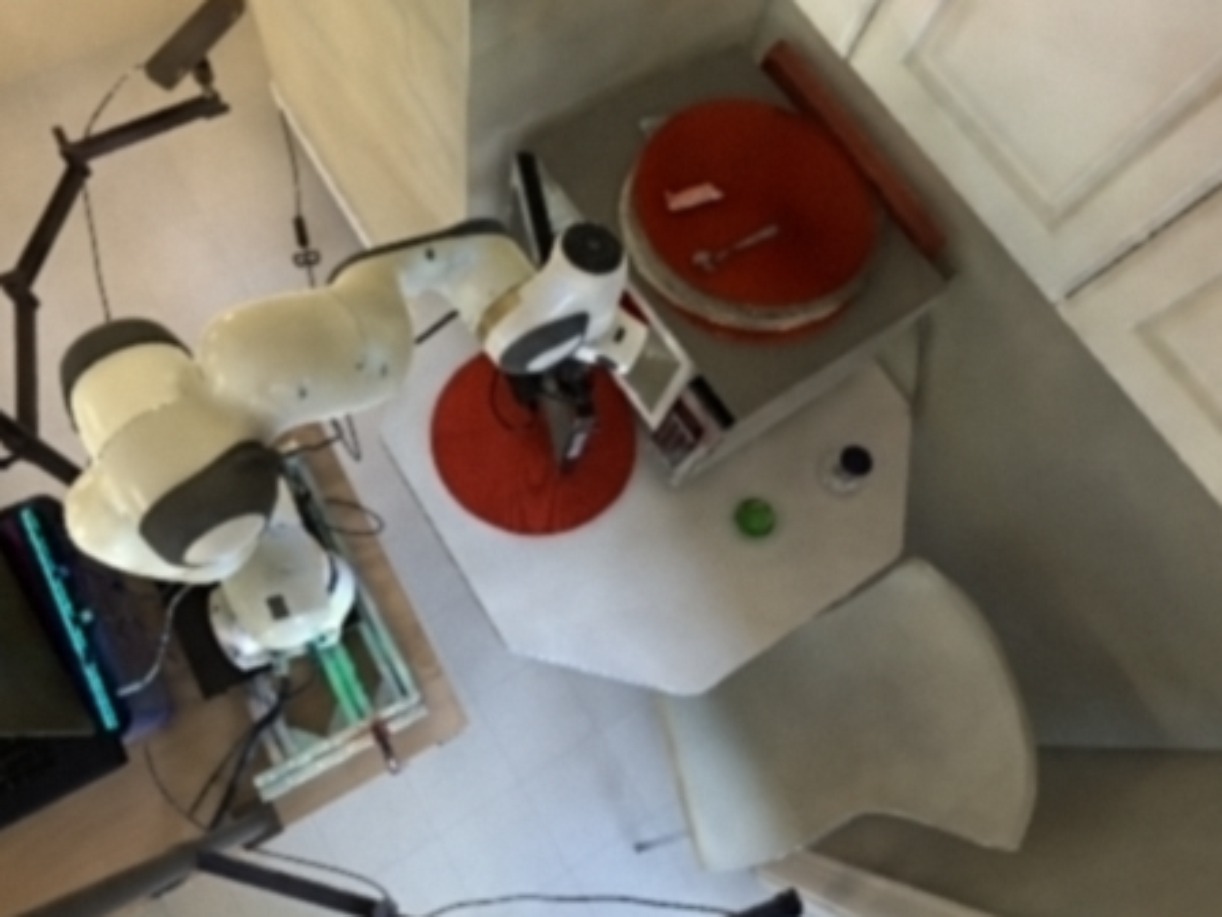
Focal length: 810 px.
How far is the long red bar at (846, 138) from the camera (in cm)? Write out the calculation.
True span ≈ 43.6 cm
Opposite edges: (769, 49), (940, 247)
Span in pixels = √((940 − 769)² + (247 − 49)²) = 262 px
Distance from the camera = focal length × true span / span in pixels = 810 × 43.6 / 262 = 134.8 cm
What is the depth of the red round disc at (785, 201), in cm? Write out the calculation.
True span ≈ 37.9 cm
Opposite edges: (635, 201), (872, 201)
Span in pixels = 872 − 635 = 237 px
Distance from the camera = focal length × true span / span in pixels = 810 × 37.9 / 237 = 129.5 cm
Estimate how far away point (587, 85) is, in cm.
128.5
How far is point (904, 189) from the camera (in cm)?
126.0
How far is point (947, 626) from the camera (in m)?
1.415
